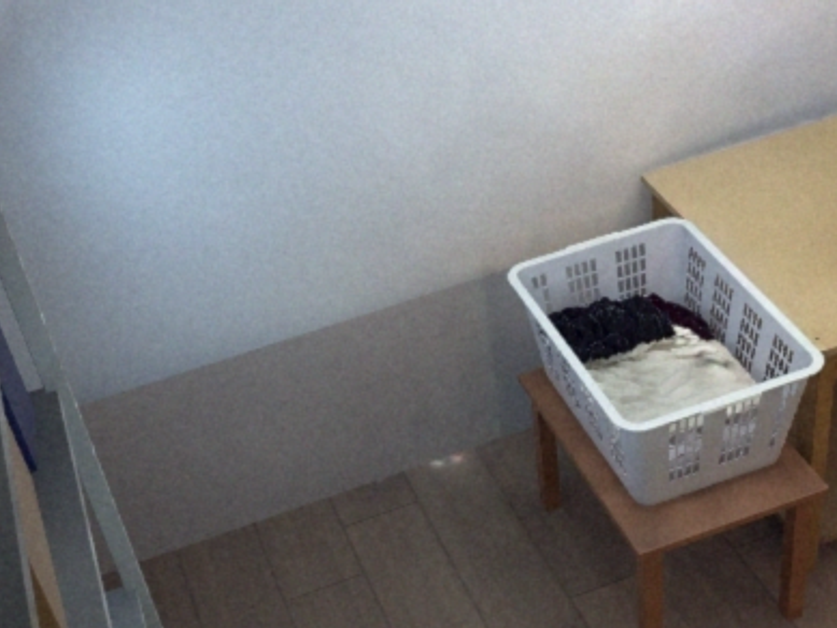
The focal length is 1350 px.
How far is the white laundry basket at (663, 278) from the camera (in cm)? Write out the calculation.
Actual size ≈ 49.4 cm
Edges: (561, 397), (778, 310)
Apparent size = √((778 - 561)² + (397 - 310)²) = 234 px
Distance from the camera = focal length · actual size / apparent size = 1350 · 49.4 / 234 = 285.0 cm
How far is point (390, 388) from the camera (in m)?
3.323
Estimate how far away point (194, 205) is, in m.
2.843
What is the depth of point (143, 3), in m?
2.554
